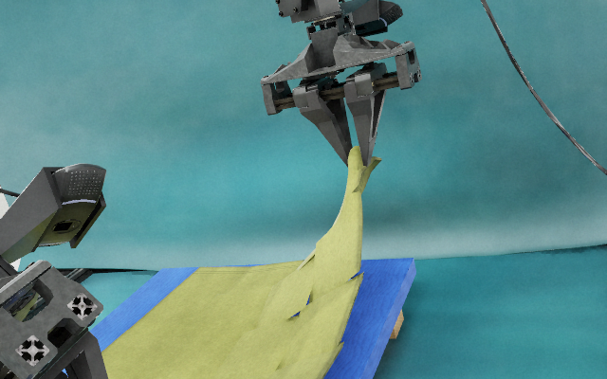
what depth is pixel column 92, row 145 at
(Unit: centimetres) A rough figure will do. 102
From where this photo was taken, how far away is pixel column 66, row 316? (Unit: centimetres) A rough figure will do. 27
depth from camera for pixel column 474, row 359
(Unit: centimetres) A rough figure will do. 62
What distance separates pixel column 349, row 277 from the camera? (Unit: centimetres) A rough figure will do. 53
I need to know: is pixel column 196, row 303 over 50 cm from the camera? Yes
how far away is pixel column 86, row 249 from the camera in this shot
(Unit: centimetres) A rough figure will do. 109
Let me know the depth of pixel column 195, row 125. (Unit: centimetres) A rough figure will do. 94
